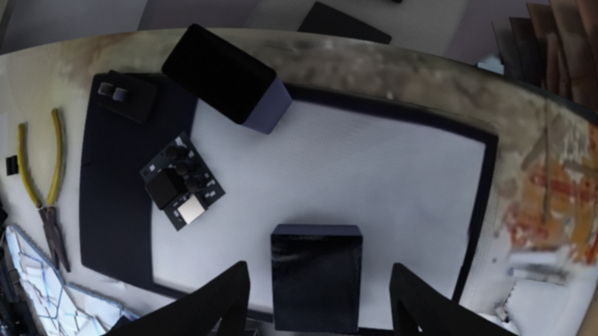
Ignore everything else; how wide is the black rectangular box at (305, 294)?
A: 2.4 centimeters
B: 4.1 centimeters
B: 4.1 centimeters
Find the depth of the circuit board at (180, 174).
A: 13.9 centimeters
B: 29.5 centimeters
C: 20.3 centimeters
A: 13.9 centimeters
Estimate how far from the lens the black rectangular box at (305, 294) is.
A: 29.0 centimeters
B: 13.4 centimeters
B: 13.4 centimeters
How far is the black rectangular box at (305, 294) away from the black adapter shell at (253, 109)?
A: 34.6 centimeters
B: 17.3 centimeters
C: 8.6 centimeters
C: 8.6 centimeters
